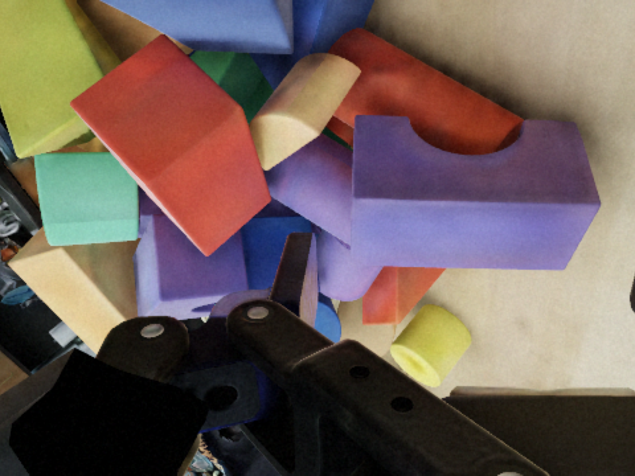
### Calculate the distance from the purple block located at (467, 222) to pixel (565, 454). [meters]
They're about 0.108 m apart.

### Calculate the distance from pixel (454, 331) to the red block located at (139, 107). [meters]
They're about 0.229 m apart.

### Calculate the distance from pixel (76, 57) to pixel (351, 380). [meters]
They're about 0.168 m apart.

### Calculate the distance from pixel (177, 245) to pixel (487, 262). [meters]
They're about 0.126 m apart.

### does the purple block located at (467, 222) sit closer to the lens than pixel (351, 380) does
no

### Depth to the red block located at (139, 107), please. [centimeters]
Roughly 17.3 cm from the viewpoint.

